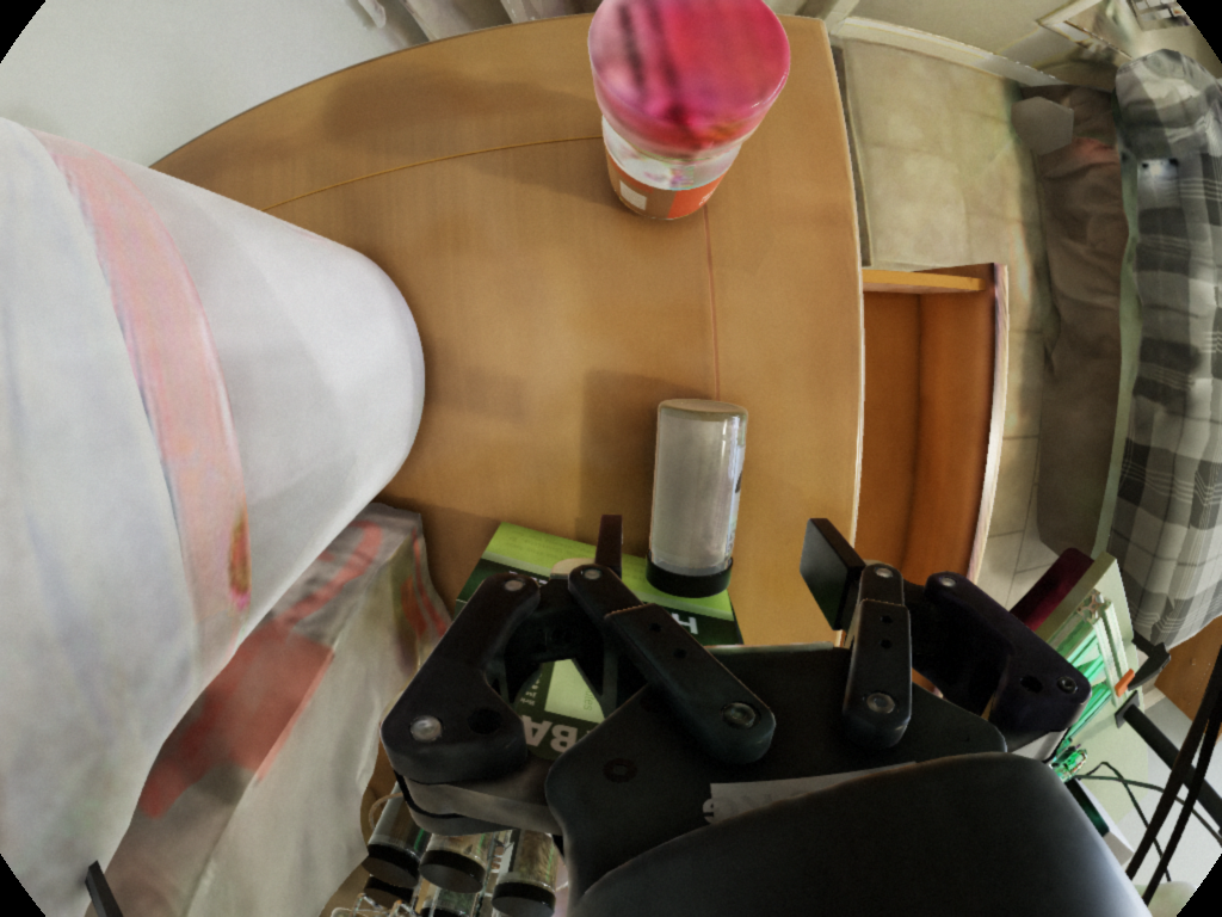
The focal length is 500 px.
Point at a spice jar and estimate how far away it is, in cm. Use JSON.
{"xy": [708, 459], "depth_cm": 21.7}
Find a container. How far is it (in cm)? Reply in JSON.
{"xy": [673, 195], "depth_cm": 17.7}
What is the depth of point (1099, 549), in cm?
82.5
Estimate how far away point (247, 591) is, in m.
0.109
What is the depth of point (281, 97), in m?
0.209
